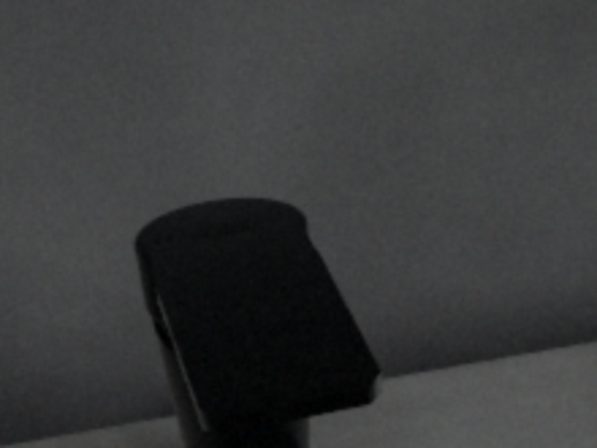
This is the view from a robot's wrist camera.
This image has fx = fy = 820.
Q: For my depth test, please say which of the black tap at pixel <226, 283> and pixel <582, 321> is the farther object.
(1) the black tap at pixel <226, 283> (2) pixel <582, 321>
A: 2
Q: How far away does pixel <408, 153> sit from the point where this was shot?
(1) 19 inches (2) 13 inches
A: 2
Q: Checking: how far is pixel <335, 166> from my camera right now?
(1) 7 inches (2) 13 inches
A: 2
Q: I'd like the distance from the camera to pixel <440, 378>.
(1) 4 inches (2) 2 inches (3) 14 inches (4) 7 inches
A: 3
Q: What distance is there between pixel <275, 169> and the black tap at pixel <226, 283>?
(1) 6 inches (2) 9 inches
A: 1
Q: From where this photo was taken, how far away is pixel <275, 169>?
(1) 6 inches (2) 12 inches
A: 2
